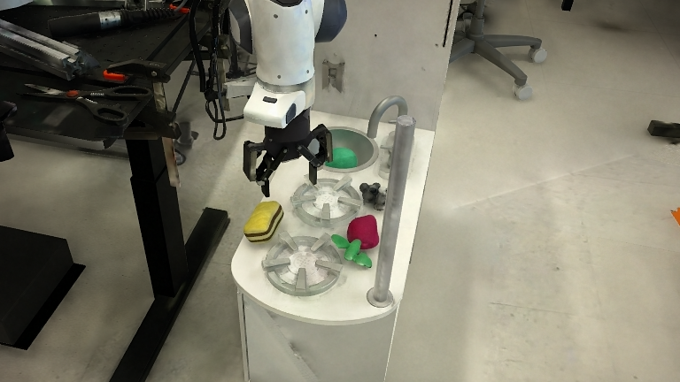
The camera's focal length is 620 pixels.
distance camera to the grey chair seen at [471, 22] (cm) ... 247
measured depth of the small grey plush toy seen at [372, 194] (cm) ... 119
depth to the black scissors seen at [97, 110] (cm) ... 94
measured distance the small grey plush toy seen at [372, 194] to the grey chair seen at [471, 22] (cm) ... 153
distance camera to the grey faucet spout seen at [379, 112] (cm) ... 118
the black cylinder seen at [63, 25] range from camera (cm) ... 108
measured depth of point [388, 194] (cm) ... 87
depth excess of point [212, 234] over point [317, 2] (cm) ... 77
